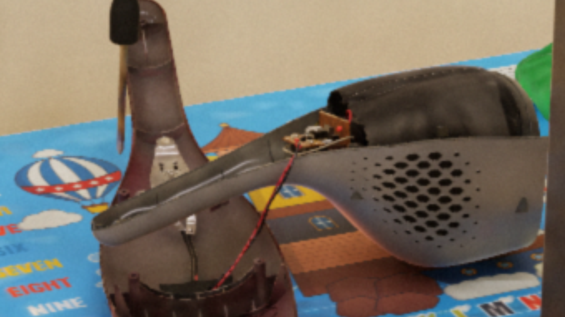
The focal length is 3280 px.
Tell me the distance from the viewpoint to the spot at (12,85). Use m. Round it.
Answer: 2.3
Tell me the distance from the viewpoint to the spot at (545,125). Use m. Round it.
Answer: 2.2
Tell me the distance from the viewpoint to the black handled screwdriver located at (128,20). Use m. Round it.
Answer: 2.0
